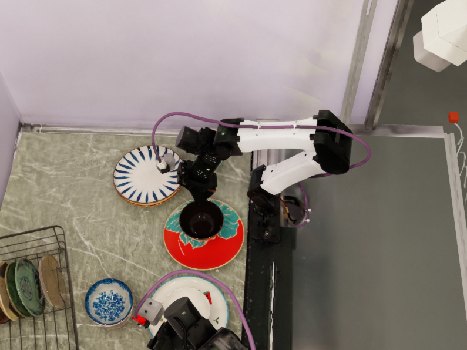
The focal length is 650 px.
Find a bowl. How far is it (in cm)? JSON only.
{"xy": [199, 226], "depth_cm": 172.0}
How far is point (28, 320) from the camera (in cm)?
167.5
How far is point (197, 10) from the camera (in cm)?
157.5
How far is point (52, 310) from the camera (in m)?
1.68
